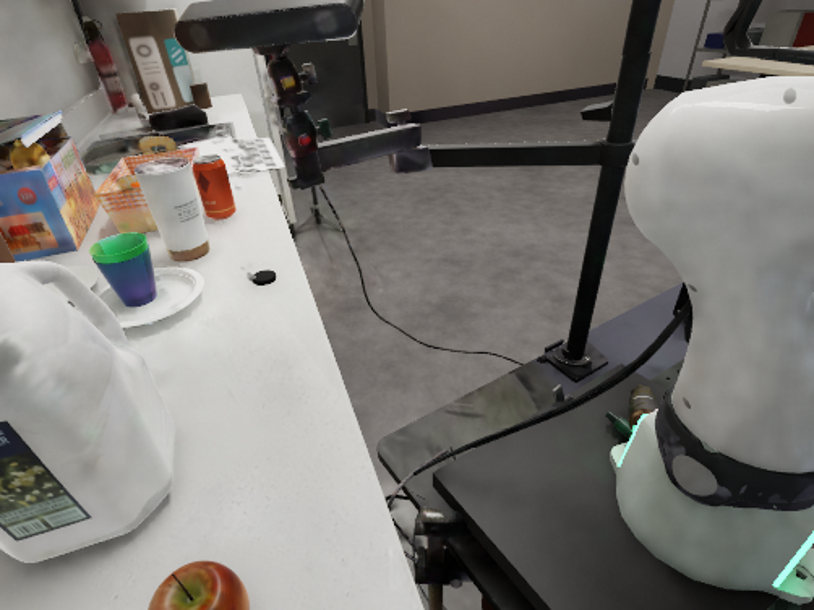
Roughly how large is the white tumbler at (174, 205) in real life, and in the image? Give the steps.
Actual size ≈ 17.8 cm
Endpoints: (159, 159), (192, 260)
Apparent size = √((192 - 159)² + (260 - 159)²) = 106 px
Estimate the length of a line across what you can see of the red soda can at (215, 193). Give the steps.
Actual size ≈ 12.8 cm
Endpoints: (206, 155), (222, 219)
Apparent size = √((222 - 206)² + (219 - 155)²) = 66 px
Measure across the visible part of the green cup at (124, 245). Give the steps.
Actual size ≈ 8.2 cm
Endpoints: (92, 257), (145, 239)
Apparent size = √((145 - 92)² + (257 - 239)²) = 56 px
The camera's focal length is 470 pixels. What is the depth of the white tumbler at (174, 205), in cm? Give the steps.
Distance = focal length × actual size / apparent size = 470 × 17.8 / 106 = 78.9 cm
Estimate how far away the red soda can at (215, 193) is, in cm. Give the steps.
Distance = focal length × actual size / apparent size = 470 × 12.8 / 66 = 91.2 cm
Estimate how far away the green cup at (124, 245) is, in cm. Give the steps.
Distance = focal length × actual size / apparent size = 470 × 8.2 / 56 = 68.8 cm
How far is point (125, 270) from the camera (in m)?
0.679
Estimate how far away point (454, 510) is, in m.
0.508
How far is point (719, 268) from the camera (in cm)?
29.2
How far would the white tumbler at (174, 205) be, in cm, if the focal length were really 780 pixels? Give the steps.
Distance = focal length × actual size / apparent size = 780 × 17.8 / 106 = 131.0 cm
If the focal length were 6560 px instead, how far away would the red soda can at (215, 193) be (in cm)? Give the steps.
Distance = focal length × actual size / apparent size = 6560 × 12.8 / 66 = 1272.2 cm
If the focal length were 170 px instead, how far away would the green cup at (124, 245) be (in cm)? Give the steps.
Distance = focal length × actual size / apparent size = 170 × 8.2 / 56 = 24.9 cm
